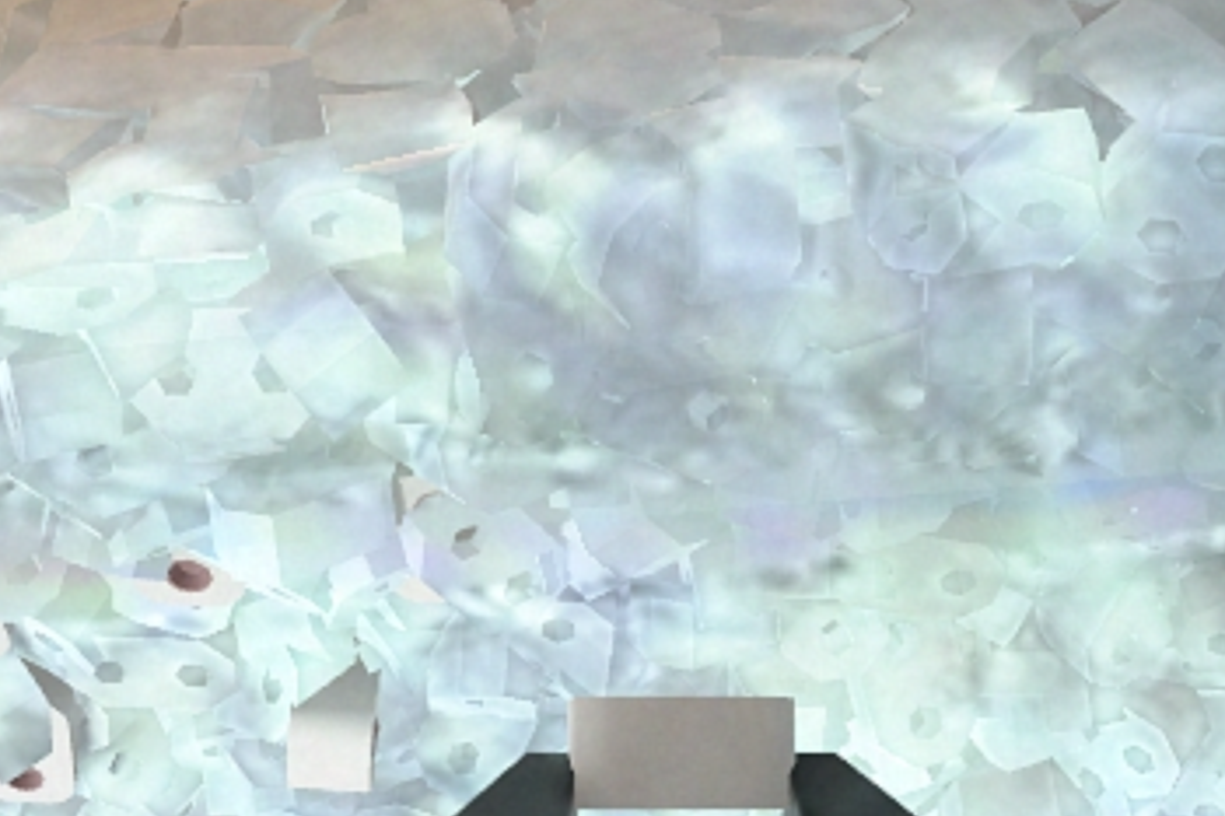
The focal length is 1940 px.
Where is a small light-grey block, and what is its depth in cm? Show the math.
Position in the image: (708, 744)
Edge pixels: (567, 752), (793, 752)
Span in pixels = 793 − 567 = 226 px
True span ≈ 1.7 cm
Depth = focal length × true span / span in pixels = 1940 × 1.7 / 226 = 14.6 cm
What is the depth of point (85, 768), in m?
0.204
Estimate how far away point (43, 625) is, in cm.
18.8
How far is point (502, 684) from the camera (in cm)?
18.9
